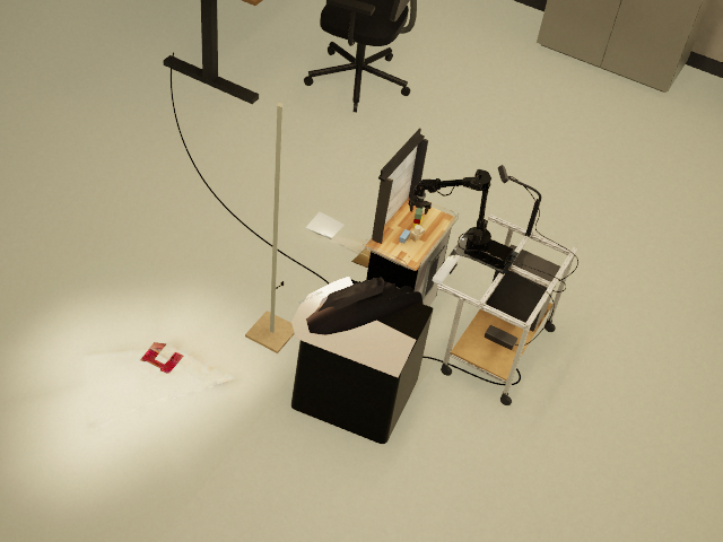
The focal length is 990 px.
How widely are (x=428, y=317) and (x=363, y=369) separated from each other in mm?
375

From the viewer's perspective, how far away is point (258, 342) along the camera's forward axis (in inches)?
178.71

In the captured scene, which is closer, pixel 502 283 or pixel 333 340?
pixel 333 340

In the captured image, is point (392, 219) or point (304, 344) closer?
point (304, 344)

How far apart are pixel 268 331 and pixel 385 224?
0.752 m

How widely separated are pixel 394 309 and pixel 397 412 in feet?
1.486

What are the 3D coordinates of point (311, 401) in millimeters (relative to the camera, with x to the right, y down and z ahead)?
(-215, 557, 4216)

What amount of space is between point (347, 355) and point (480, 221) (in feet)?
2.655

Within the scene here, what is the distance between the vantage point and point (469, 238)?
13.780ft

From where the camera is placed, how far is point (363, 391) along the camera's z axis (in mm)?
4027

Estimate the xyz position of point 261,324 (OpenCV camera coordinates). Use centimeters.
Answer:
(-46.6, 25.0, 460.3)

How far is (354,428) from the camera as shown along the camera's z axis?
13.863 feet

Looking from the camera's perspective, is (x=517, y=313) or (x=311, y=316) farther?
(x=517, y=313)

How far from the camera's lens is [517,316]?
4509 mm

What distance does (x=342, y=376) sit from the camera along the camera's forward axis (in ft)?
13.172

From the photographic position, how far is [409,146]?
4.205 metres

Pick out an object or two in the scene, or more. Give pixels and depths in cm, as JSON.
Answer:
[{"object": "black box", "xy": [330, 368], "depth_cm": 401.2}, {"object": "black jacket", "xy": [380, 295], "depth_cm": 412.0}]

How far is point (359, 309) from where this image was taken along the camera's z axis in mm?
4051
